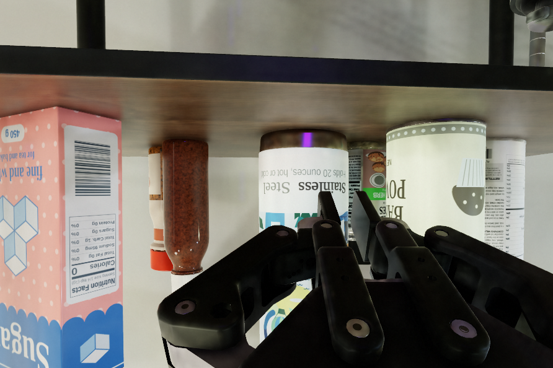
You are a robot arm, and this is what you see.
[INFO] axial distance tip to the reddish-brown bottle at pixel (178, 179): 4.0in
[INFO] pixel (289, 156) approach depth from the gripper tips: 2.7in
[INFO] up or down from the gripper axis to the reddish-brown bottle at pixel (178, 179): Down
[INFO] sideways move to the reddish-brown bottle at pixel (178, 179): Left: 5.0in
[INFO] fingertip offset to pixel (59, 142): Left: 6.2in; up: 1.3in; forward: 0.7in
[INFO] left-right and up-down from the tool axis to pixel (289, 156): Left: 1.1in; up: 0.4in
